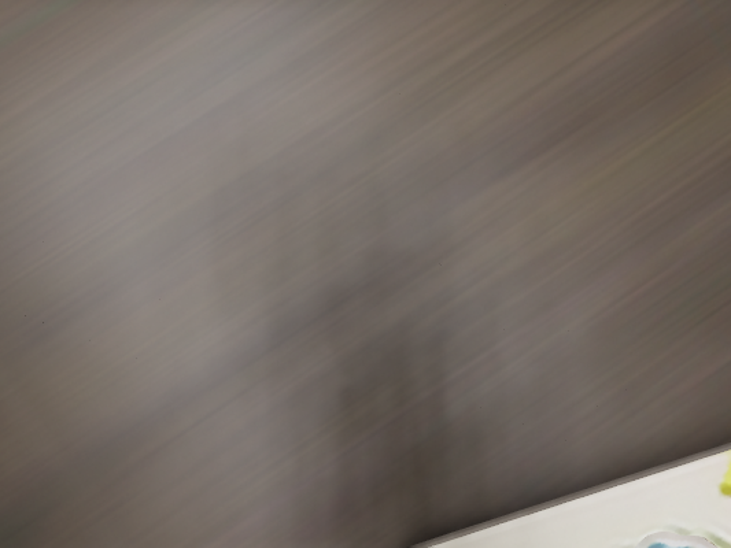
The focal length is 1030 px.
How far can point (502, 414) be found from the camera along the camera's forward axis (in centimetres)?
21.0

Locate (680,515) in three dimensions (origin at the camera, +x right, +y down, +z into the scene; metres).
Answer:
(0.063, 0.048, 0.206)

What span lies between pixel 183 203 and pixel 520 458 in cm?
8.6

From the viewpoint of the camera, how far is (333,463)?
20.8 centimetres

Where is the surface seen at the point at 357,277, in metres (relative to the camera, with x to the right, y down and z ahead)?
(-0.002, 0.001, 0.210)

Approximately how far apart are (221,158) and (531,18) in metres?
0.070

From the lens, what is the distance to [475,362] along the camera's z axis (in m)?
0.211

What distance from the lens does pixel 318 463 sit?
20.8 centimetres

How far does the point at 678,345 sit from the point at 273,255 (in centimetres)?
8.6

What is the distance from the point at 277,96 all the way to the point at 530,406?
0.082m

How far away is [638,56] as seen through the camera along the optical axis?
0.705ft

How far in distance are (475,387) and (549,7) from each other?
0.263ft

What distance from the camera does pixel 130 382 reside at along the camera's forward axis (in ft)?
0.677

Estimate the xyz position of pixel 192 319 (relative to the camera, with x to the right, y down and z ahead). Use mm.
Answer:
(-35, 9, 208)

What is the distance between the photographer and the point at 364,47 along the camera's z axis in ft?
0.694

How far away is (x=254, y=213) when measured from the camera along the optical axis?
20.9cm

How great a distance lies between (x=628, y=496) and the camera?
8.08 inches

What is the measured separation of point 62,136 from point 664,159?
0.123 m
